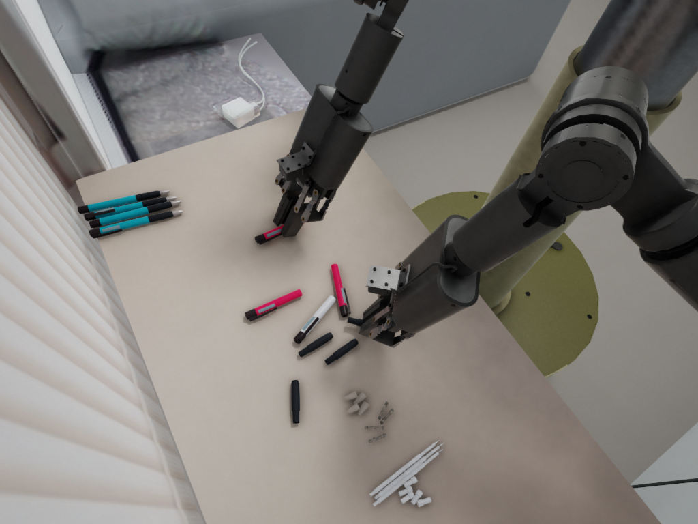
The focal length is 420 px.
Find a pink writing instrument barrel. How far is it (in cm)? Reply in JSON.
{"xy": [281, 301], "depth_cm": 58.6}
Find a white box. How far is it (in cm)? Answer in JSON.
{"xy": [247, 113], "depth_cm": 99.0}
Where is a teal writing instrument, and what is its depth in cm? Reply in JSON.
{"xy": [99, 233], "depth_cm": 61.7}
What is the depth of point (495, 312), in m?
1.047
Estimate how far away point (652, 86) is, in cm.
52.1
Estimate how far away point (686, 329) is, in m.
1.506
